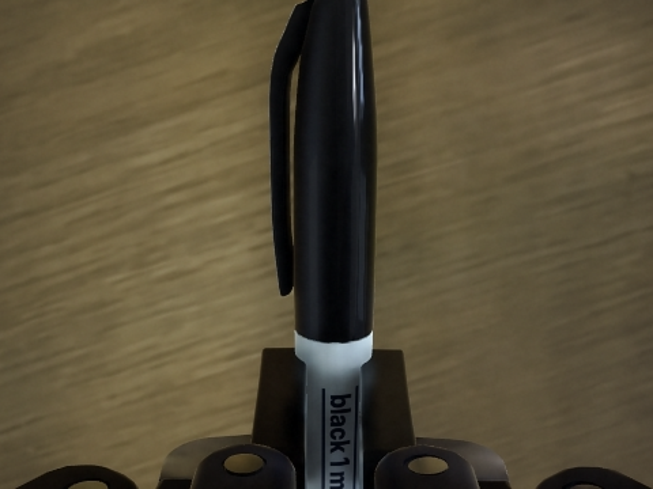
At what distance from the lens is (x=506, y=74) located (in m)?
0.20

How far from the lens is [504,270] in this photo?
0.22 metres

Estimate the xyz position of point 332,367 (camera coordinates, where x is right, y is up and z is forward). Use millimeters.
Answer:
(1, -19, 158)

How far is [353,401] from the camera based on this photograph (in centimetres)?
16.1

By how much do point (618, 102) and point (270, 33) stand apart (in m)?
0.07

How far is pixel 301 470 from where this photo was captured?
13.2 centimetres

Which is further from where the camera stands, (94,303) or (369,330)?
(94,303)

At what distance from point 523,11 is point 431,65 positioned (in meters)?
0.02

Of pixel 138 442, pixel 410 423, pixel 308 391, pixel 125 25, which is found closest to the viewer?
pixel 410 423

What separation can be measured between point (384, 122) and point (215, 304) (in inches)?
2.09

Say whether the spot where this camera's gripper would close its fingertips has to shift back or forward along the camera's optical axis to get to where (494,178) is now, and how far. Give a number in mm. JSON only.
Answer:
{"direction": "forward", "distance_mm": 40}

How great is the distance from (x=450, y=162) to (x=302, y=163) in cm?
6.6

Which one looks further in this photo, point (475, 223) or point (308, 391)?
point (475, 223)

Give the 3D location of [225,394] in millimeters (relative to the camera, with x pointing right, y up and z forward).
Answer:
(-22, -33, 225)

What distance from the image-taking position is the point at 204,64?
203mm

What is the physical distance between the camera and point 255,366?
22.3 cm

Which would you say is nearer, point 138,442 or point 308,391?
point 308,391

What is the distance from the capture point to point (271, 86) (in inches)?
5.90

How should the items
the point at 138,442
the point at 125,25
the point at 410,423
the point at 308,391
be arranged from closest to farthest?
the point at 410,423, the point at 308,391, the point at 125,25, the point at 138,442

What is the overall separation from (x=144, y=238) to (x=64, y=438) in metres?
0.05

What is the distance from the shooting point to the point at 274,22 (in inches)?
7.92

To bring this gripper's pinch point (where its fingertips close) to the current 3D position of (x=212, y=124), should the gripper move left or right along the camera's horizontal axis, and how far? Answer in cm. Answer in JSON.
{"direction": "left", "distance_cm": 2.4}

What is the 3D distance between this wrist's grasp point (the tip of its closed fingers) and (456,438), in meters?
0.07

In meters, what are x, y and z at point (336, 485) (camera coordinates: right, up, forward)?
(0.002, -0.039, 0.165)

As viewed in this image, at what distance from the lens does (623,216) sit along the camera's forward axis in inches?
8.40

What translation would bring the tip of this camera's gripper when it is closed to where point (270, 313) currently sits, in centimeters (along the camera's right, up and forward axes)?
(-1.3, 1.2, 4.9)

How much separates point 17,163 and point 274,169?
0.08 metres
